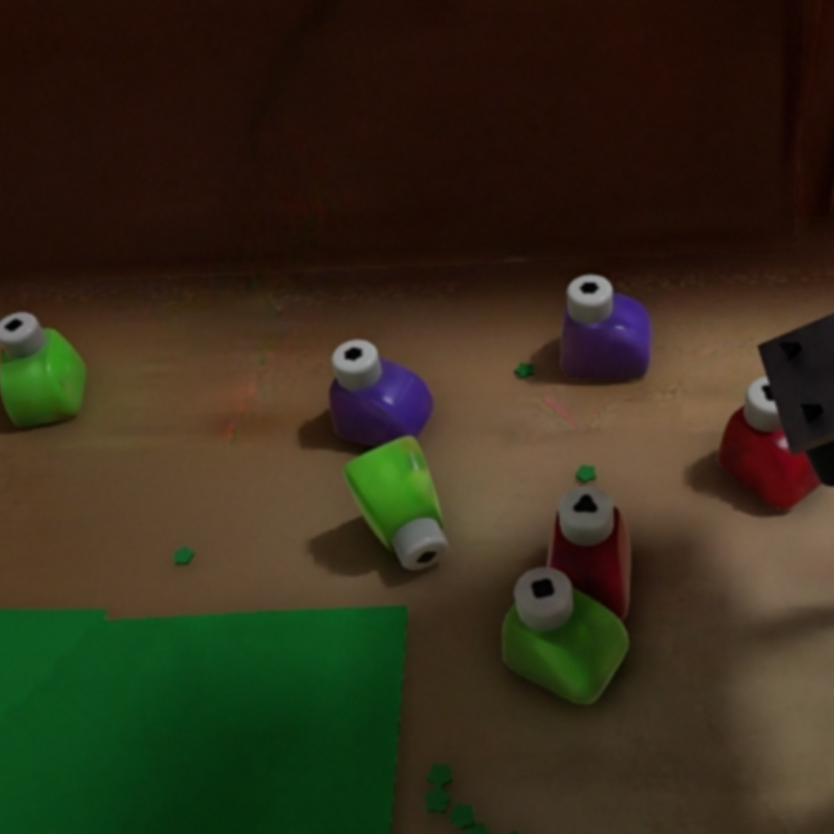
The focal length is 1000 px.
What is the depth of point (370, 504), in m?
0.30
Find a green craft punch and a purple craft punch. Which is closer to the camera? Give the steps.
Green craft punch: pixel (581, 666), depth ≈ 26.9 cm
Purple craft punch: pixel (390, 398), depth ≈ 33.4 cm
Depths: 26.9 < 33.4
Closer to the camera: green craft punch
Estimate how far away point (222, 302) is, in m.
0.41
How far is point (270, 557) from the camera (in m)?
0.32
